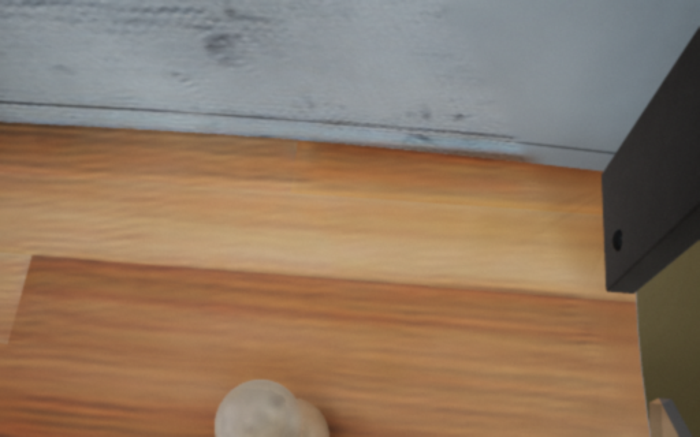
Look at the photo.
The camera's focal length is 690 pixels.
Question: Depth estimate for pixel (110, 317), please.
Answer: approximately 22.6 cm

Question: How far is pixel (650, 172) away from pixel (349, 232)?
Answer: approximately 9.4 cm

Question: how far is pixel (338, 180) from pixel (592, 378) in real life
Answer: approximately 10.3 cm

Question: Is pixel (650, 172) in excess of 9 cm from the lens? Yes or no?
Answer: yes

